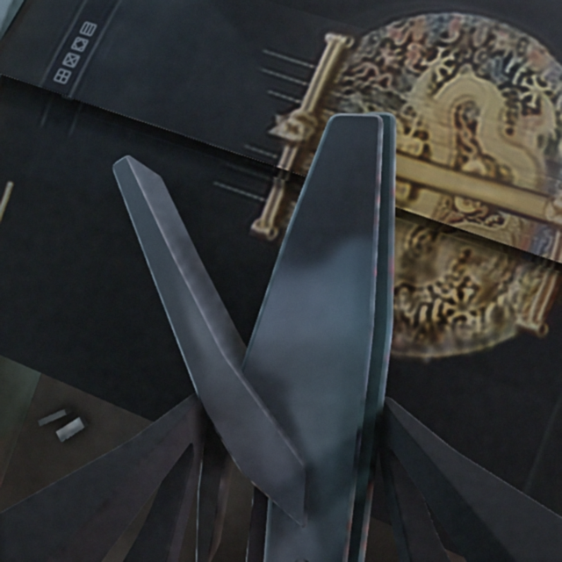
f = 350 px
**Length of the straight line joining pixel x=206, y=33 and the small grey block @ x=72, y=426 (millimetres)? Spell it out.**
Two hundred ninety-three millimetres.

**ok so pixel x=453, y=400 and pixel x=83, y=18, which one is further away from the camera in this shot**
Pixel x=83, y=18.

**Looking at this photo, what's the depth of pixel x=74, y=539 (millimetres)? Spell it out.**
Forty-nine millimetres.

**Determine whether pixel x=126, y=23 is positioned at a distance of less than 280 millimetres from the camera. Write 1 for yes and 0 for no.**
1

